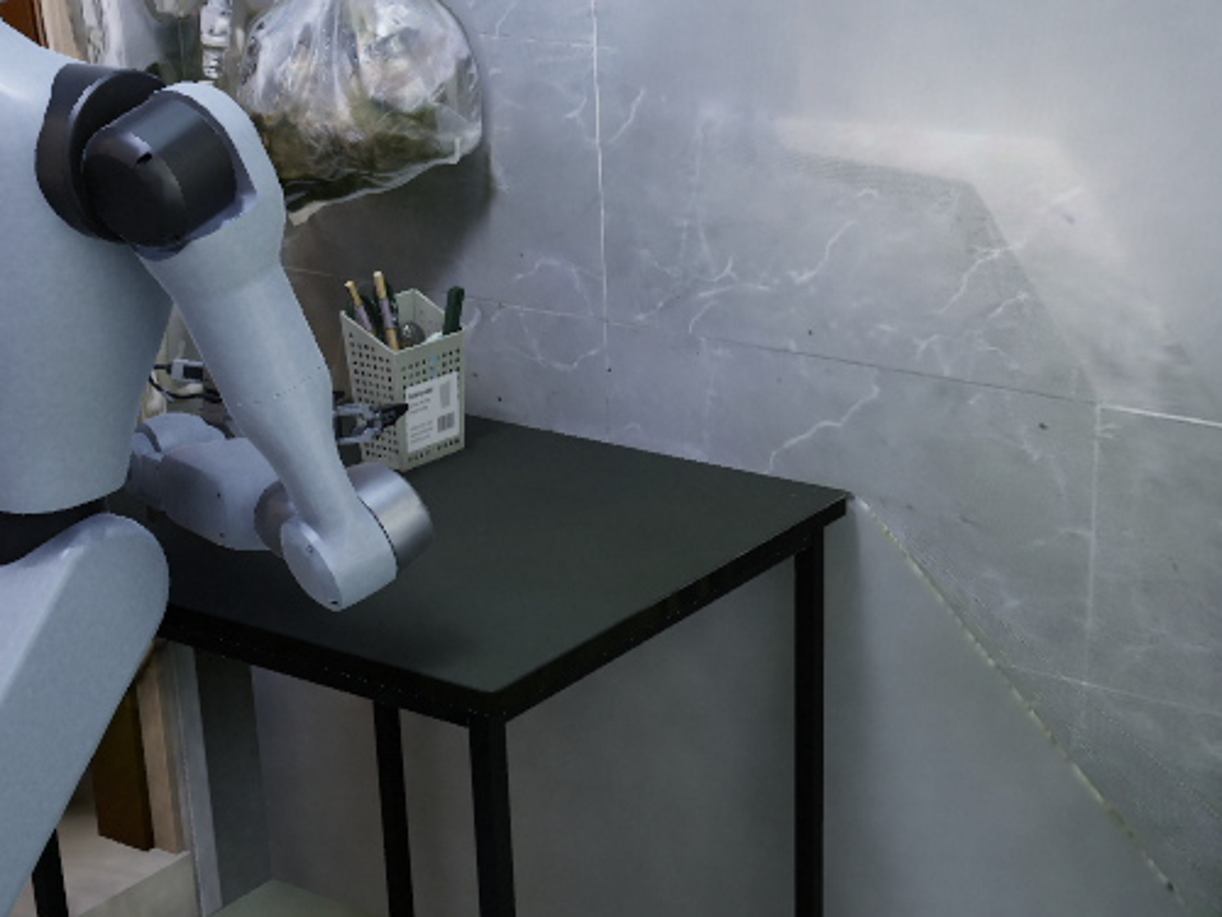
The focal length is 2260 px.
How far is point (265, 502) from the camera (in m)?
1.966
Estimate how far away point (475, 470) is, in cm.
244.6
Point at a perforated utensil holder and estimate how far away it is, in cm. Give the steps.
Location: (438, 419)
Edges: (352, 393), (464, 376)
Apparent size = √((464 − 352)² + (393 − 376)²) = 113 px
Actual size ≈ 12.7 cm
Depth = focal length × actual size ÷ apparent size = 2260 × 12.7 ÷ 113 = 254.0 cm
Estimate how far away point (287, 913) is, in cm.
303.4
